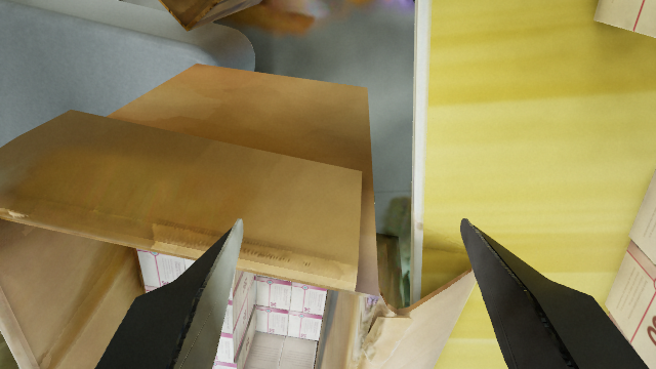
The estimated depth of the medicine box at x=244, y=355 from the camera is 52.4 centimetres.
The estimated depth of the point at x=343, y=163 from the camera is 30.7 centimetres.
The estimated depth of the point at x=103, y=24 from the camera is 58.7 centimetres.
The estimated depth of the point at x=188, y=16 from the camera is 49.5 centimetres.
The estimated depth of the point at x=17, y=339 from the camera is 25.9 centimetres.
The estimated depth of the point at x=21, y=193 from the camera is 19.7 centimetres.
